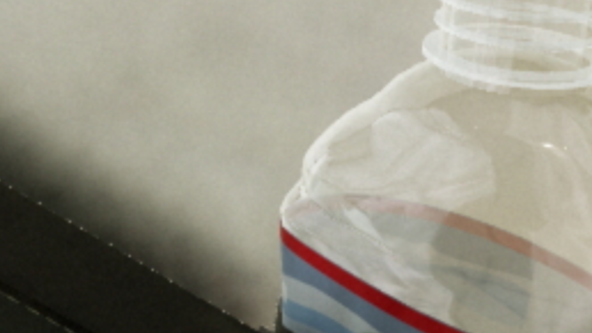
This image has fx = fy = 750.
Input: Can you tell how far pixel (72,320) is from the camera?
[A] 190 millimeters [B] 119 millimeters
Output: [A]
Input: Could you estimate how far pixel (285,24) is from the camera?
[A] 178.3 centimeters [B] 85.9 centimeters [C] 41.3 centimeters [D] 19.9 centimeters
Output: [D]
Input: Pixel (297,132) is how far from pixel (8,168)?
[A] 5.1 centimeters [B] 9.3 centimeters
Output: [B]
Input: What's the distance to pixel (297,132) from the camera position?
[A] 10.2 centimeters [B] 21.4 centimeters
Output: [B]
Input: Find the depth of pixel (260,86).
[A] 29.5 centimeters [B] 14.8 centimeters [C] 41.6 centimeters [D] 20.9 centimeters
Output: [D]
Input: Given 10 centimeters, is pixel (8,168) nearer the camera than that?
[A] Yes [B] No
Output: [B]
